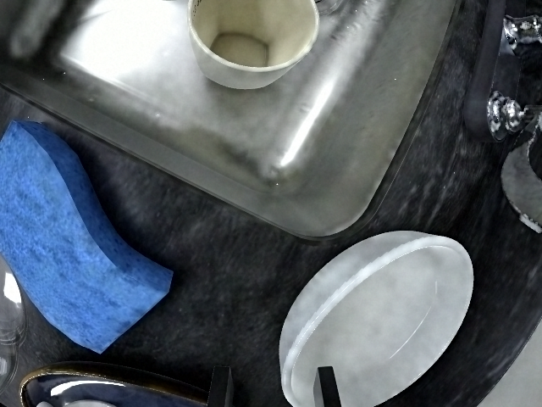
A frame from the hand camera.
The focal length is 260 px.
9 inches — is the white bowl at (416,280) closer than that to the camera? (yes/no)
Yes

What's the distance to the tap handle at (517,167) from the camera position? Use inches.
3.9 inches

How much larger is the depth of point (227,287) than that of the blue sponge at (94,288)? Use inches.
1.7 inches

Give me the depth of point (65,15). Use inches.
7.1 inches

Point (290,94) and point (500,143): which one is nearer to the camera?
Point (500,143)

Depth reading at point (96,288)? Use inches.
4.0 inches

